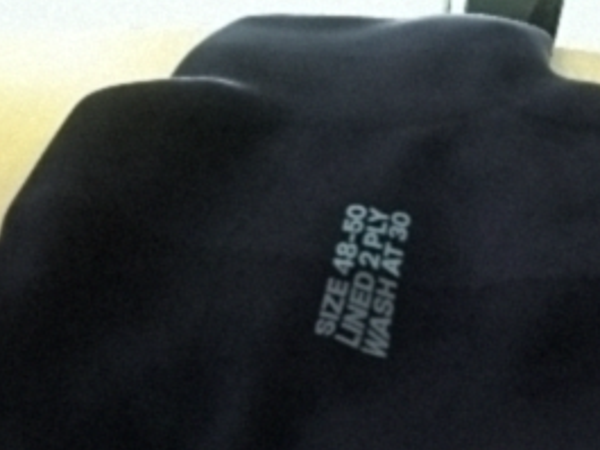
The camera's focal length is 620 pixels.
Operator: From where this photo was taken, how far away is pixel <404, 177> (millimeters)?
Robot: about 229 mm
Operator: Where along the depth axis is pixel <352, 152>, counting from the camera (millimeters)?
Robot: about 238 mm
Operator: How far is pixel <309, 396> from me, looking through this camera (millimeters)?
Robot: about 187 mm
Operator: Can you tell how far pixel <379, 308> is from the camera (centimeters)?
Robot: about 20.4 cm
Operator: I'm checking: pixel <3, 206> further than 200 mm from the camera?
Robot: yes
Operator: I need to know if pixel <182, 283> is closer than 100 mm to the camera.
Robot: no
